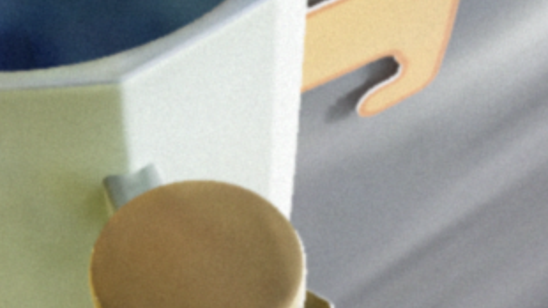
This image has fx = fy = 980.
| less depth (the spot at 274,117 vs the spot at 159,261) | The spot at 159,261. |
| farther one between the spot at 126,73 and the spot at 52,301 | The spot at 52,301. |
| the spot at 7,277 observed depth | 14.5 centimetres. |
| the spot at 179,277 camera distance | 9.9 centimetres. |
